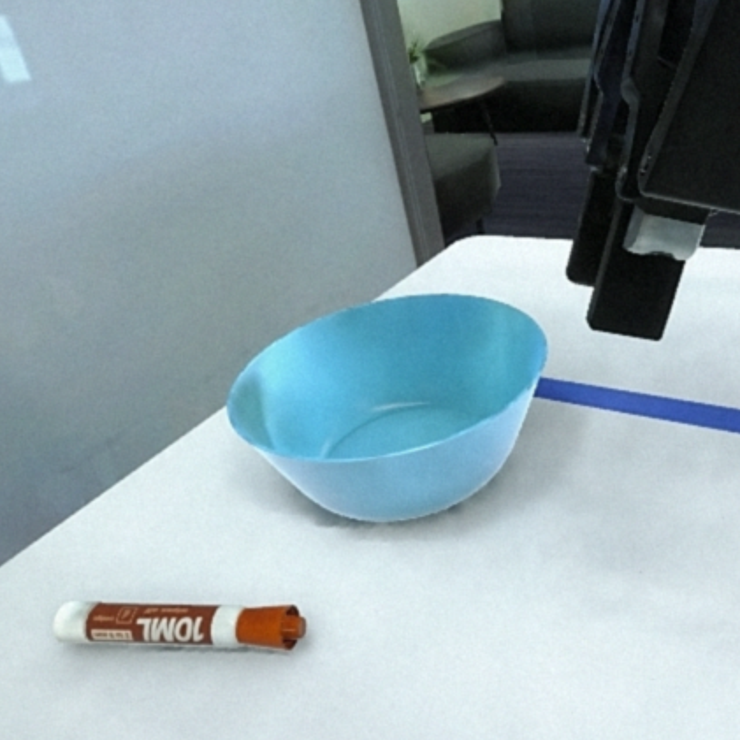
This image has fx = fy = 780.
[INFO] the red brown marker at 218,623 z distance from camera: 363 mm
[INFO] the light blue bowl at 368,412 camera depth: 513 mm
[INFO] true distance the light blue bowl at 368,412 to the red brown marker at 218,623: 183 mm
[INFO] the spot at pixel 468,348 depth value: 491 mm
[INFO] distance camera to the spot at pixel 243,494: 474 mm
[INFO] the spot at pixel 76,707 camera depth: 366 mm
